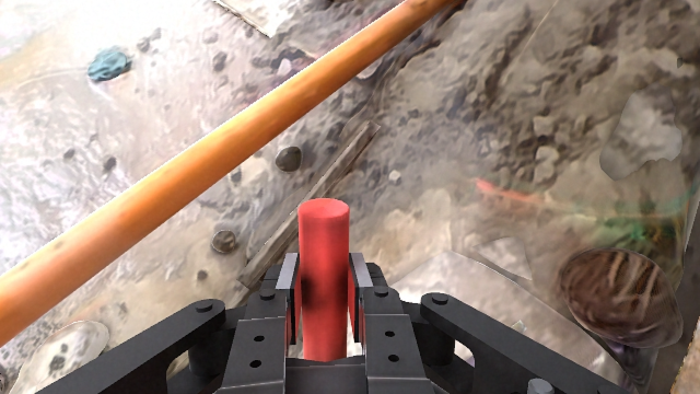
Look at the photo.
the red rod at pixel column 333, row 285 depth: 141 millimetres
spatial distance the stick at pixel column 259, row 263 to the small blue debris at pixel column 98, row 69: 794 millimetres
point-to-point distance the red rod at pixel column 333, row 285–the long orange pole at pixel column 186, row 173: 568 millimetres
